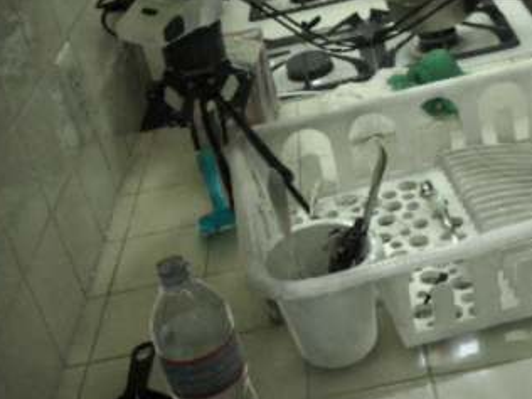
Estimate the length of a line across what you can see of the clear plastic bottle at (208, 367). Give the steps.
Actual size ≈ 6.1 cm
Opposite edges: (167, 382), (244, 356)
Size in pixels = √((244 - 167)² + (382 - 356)²) = 81 px
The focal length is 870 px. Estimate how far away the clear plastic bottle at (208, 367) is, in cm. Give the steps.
Depth = focal length × actual size / size in pixels = 870 × 6.1 / 81 = 65.5 cm
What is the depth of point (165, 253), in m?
1.021
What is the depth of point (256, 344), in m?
0.848
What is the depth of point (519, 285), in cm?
78.0
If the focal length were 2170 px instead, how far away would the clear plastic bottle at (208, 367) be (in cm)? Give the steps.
Depth = focal length × actual size / size in pixels = 2170 × 6.1 / 81 = 163.4 cm
